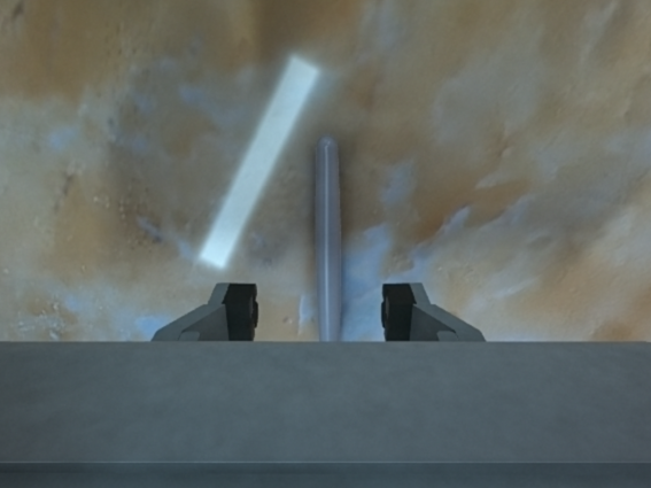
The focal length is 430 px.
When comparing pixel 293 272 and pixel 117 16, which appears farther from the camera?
pixel 293 272

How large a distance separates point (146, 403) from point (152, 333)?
0.119 m

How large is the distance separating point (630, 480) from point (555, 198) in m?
0.121

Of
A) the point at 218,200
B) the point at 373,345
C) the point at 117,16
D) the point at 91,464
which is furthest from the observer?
the point at 218,200

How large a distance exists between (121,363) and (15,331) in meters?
0.138

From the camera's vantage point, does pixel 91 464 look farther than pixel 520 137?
No

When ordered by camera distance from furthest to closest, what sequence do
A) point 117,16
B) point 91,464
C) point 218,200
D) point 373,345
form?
point 218,200 → point 117,16 → point 373,345 → point 91,464

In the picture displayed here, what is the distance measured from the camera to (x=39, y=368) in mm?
104

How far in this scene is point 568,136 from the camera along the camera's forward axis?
0.546 ft

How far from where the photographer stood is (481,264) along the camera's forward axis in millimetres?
191

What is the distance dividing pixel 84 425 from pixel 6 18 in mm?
143

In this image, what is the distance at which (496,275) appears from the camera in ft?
0.633

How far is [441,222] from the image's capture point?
0.596 ft

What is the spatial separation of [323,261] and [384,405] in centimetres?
9.0

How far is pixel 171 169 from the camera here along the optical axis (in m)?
0.170

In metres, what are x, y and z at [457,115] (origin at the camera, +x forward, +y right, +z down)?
(0.163, 0.050, -0.049)

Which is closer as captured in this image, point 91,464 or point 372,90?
point 91,464

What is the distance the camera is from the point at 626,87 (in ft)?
0.522

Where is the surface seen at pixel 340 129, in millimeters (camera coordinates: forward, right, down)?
(164, 6, -44)

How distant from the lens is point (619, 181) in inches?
6.89

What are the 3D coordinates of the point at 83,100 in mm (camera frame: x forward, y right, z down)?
(158, -91, -54)

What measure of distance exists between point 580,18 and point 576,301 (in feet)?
0.395

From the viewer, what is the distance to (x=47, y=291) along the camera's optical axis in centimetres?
19.4
